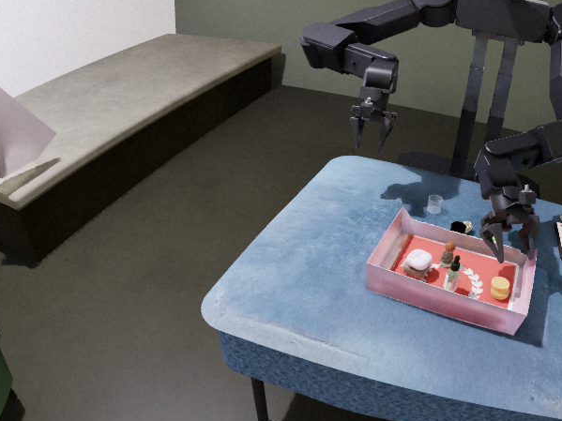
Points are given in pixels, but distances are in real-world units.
Operator: how far away is the spot at pixel x=402, y=243 from the spot at pixel x=409, y=267
Round it.
Robot: Looks like 11 cm.
Operator: How far from the spot at pixel x=353, y=34 is the spot at pixel x=437, y=167? Round it.
Robot: Close to 84 cm.
Operator: What's the distance from my viewpoint to the spot at pixel x=409, y=267? Round it.
Robot: I'd estimate 91 cm.
